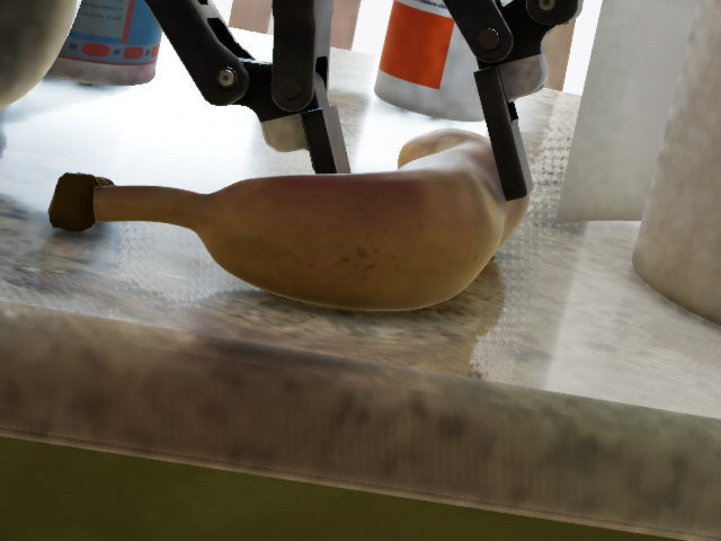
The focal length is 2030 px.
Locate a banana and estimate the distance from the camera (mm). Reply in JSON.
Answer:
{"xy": [286, 224], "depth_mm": 512}

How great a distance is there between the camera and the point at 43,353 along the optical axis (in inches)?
18.45

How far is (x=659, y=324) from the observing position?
58.7 centimetres

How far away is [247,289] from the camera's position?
20.83 inches

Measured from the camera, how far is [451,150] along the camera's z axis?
0.60m

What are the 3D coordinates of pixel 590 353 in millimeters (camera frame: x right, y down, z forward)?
(61, 22, 541)

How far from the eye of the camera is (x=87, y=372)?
0.47 meters

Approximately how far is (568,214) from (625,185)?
3.1 centimetres

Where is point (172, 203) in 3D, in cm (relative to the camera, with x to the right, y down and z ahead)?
(-4.9, -1.7, 53.0)

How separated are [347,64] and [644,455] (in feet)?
1.48

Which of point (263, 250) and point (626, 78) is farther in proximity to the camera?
point (626, 78)

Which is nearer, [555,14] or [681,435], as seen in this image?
[681,435]

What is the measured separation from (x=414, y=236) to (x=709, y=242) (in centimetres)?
12.0

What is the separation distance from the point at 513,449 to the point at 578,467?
17 millimetres

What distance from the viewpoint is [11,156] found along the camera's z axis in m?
0.61

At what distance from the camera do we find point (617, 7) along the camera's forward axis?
2.179 ft

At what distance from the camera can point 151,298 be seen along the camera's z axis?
50.3cm
